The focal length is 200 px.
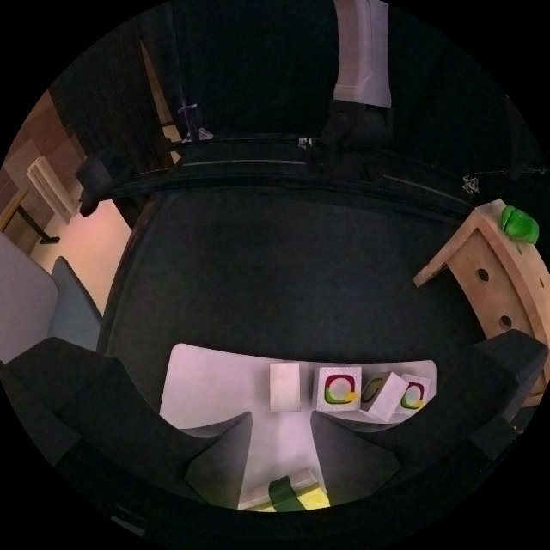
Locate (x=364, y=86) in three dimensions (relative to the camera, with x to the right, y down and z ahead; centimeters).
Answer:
(10.3, -21.6, 14.3)

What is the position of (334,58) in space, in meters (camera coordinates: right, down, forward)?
(0.120, -0.438, 0.225)

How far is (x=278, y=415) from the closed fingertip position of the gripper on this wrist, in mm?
52

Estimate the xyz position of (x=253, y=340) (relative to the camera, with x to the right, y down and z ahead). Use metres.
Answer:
(-0.020, 0.062, 0.185)

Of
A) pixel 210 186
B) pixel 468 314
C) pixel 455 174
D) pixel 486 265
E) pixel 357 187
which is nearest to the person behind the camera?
pixel 486 265

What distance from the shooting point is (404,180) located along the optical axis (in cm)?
32.5

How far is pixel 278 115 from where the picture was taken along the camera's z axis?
34.7 centimetres

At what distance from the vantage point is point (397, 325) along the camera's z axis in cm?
18.9

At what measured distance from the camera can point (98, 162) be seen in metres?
0.249

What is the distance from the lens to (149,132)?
0.868 feet

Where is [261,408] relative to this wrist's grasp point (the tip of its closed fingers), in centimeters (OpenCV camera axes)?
(-1.5, 2.7, 4.4)

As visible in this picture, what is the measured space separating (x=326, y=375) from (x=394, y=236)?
0.702 ft

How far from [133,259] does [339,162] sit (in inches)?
13.02

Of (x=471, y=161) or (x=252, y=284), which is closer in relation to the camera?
(x=252, y=284)

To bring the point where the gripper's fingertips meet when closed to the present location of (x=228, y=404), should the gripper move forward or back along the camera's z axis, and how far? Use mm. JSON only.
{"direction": "forward", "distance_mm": 45}

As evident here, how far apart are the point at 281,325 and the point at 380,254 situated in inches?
6.04

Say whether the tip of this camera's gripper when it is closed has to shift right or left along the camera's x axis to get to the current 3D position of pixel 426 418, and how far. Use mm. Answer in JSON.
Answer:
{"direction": "right", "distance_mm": 22}

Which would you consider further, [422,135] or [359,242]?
[422,135]

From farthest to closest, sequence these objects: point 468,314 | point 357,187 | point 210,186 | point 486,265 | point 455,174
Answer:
point 455,174, point 210,186, point 357,187, point 468,314, point 486,265

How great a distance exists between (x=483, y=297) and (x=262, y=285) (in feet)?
0.770

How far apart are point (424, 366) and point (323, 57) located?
53.7 cm

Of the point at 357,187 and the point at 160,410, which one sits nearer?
the point at 160,410

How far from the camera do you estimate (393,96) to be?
0.253 meters

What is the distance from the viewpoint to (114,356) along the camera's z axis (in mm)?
169

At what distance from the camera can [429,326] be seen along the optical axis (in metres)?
0.185

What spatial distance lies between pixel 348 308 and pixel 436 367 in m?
0.134

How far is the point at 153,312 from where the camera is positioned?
0.197m
